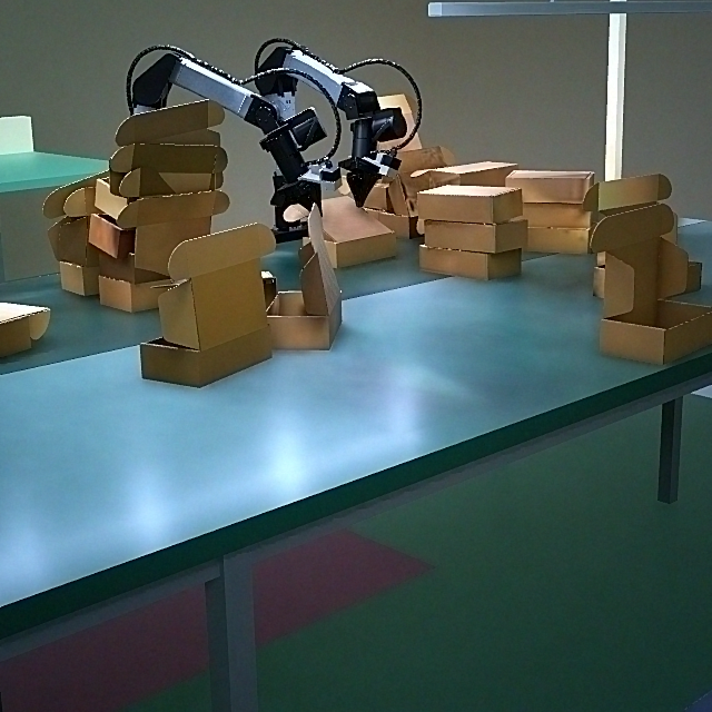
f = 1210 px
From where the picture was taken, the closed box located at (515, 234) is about 8.2 feet away.
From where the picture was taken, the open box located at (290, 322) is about 6.5 feet away.
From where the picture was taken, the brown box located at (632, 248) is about 6.4 feet away.
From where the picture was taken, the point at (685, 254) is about 6.5 feet away.
